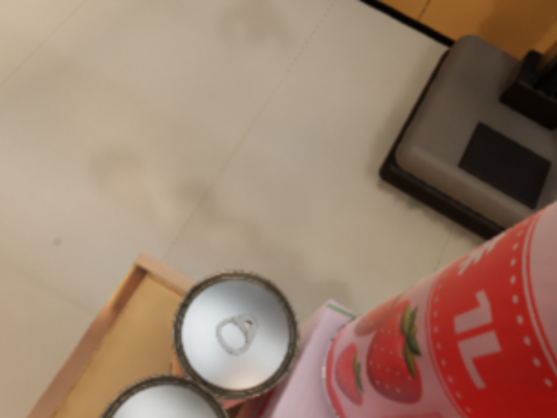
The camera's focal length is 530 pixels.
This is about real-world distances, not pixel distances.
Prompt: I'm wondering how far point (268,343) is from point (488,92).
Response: around 123 centimetres

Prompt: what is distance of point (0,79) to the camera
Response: around 134 centimetres

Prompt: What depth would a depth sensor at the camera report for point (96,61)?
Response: around 142 centimetres

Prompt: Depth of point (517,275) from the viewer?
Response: around 16 centimetres

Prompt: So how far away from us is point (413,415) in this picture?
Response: around 23 centimetres

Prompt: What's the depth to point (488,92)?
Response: around 137 centimetres

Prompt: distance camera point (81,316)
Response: around 115 centimetres

